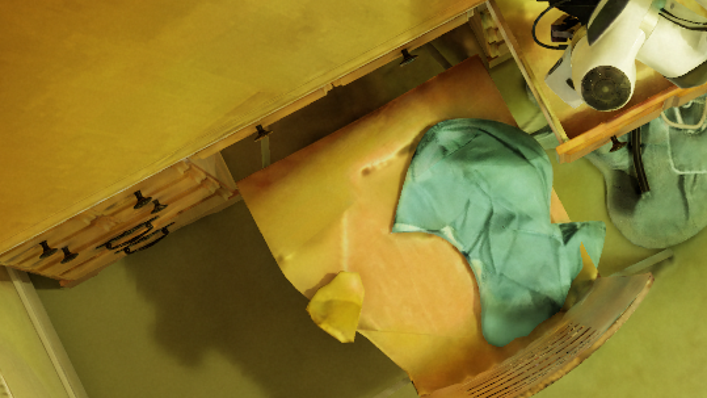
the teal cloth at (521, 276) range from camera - 12.9ft.
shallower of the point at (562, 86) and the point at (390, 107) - The point at (562, 86).
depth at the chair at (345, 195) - 13.2ft.
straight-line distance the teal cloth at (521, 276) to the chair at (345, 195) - 1.1ft.
